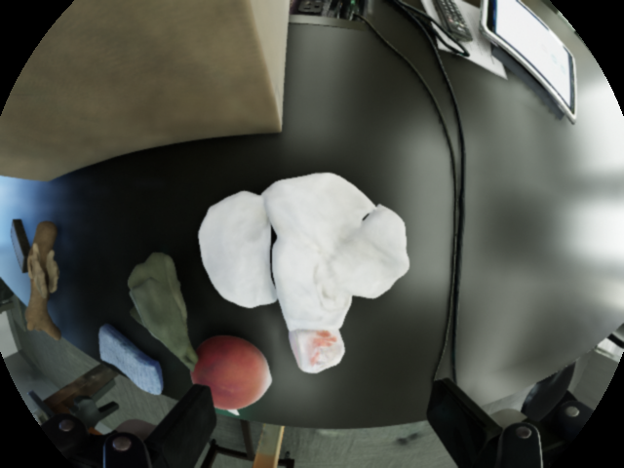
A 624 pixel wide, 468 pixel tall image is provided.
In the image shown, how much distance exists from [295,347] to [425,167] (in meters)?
0.22

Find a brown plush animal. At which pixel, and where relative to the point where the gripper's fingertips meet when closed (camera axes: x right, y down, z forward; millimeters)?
(53, 235), offset (-421, -65, 118)

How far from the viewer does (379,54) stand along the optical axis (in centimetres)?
21.0

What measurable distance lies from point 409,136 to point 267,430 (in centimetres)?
57.7

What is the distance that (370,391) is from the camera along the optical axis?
0.23 m

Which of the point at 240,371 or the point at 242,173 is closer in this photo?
the point at 240,371

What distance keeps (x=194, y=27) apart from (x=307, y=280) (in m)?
0.17

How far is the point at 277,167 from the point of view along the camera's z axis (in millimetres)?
217

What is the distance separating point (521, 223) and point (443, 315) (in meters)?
0.17

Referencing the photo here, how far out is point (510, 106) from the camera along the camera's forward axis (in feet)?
0.70

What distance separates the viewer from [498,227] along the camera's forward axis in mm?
221

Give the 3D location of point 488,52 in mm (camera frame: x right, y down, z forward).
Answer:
(284, -292, 205)

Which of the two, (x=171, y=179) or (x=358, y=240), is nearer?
(x=358, y=240)

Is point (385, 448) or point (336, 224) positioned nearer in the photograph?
point (336, 224)

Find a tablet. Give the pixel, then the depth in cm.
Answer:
(502,58), 19.7 cm

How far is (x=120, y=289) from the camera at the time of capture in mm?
222

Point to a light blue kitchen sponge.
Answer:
(134, 366)

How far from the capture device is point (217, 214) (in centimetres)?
17.9

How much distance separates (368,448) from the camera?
1.03 meters

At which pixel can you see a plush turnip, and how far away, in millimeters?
[251,375], 176 millimeters

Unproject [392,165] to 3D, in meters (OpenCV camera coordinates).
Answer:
(0.082, -0.070, 0.217)
